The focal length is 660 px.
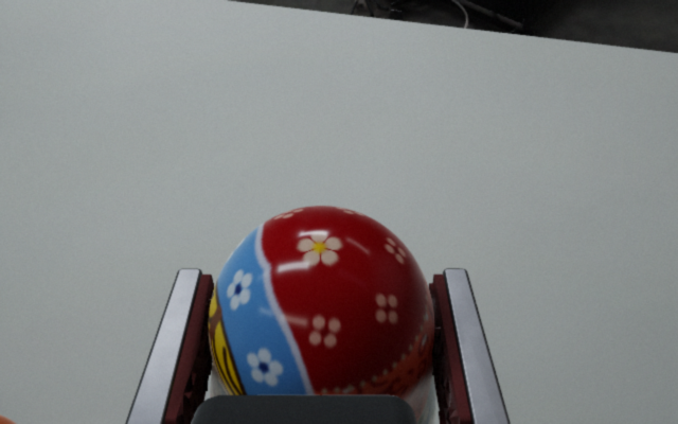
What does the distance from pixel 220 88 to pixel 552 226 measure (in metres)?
0.20

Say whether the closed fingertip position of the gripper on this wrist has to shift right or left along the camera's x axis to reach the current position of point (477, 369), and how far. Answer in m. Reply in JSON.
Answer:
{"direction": "right", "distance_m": 0.030}

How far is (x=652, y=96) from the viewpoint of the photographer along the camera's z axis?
0.38 metres

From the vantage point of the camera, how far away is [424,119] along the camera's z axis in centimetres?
37.1

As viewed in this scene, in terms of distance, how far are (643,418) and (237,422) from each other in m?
0.24

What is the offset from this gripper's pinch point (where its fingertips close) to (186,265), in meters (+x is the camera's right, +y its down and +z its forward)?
(-0.067, 0.005, 0.155)

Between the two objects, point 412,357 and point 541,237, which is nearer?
point 412,357

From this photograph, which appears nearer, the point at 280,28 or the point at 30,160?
the point at 30,160

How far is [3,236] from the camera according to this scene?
0.32m

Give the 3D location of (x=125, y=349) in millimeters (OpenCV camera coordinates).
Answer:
(-90, 58, 280)

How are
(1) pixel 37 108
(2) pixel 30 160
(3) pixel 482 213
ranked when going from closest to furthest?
(3) pixel 482 213 → (2) pixel 30 160 → (1) pixel 37 108

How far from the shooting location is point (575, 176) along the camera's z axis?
0.34m

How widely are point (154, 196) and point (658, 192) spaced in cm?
25.5

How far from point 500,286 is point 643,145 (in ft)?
0.42

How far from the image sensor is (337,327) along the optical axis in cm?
11.2

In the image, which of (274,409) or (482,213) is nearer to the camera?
(274,409)

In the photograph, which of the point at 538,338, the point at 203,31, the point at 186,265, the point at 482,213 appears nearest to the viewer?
the point at 538,338

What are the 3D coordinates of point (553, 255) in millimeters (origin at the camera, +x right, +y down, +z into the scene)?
(101, 21, 312)

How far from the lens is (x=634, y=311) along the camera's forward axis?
0.962 feet

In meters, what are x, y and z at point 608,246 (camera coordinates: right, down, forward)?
(0.128, 0.016, 0.316)

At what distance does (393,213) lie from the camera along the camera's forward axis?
0.33m

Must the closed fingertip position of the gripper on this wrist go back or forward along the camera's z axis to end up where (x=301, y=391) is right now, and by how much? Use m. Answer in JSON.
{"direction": "back", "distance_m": 0.038}

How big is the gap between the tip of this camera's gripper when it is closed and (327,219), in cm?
3.6

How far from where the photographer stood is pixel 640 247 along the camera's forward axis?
0.32 m

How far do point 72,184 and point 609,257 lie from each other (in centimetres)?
26.6

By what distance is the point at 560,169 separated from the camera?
347mm
